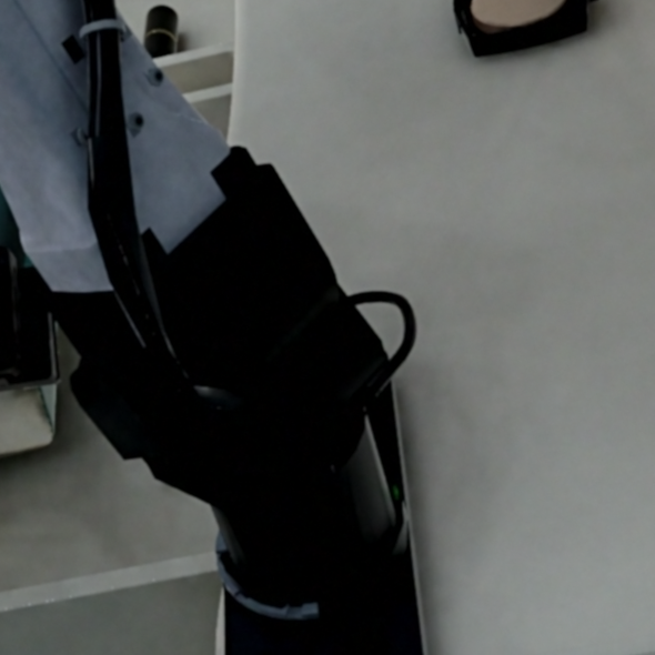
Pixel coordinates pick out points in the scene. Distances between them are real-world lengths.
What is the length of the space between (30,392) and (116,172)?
0.407m

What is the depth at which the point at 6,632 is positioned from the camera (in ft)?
2.286

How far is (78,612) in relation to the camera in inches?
27.19

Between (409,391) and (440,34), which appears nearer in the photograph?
(409,391)

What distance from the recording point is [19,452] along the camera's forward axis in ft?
2.859

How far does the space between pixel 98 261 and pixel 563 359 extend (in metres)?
0.236

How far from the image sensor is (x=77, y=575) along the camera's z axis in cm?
82.7

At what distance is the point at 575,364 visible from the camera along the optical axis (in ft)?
2.164

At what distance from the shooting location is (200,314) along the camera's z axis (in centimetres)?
50.7

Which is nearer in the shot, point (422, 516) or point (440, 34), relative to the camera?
point (422, 516)

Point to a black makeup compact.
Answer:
(553, 6)

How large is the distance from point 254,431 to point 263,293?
50 mm

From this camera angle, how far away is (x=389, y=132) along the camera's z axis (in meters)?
0.807

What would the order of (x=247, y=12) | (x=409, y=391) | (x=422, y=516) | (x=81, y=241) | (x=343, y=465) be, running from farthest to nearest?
(x=247, y=12) → (x=409, y=391) → (x=422, y=516) → (x=343, y=465) → (x=81, y=241)

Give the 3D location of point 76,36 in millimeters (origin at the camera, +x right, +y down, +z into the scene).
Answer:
(-75, -86, 483)

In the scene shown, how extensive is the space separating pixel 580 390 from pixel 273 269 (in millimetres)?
175

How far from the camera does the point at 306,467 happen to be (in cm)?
54.2

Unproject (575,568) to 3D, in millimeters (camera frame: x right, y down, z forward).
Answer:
(88, 86, 584)
